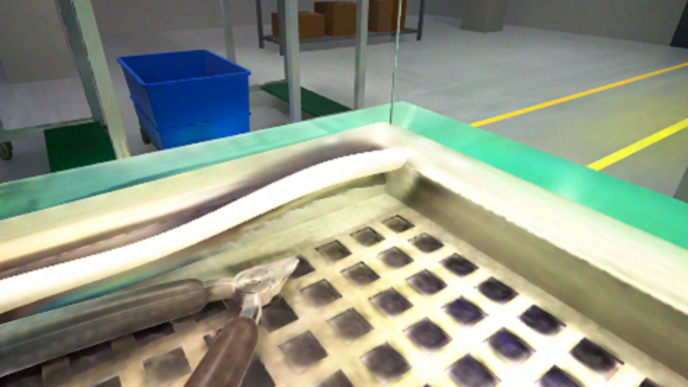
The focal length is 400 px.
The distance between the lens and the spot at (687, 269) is 12cm.
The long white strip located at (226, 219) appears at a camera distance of 15cm.
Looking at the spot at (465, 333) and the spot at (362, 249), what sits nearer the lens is the spot at (465, 333).
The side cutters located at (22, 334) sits 11cm from the camera.
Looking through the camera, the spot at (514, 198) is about 16cm away.
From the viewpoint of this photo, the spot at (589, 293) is 14cm away.
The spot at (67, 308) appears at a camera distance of 12cm.
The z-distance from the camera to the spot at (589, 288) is 14cm.
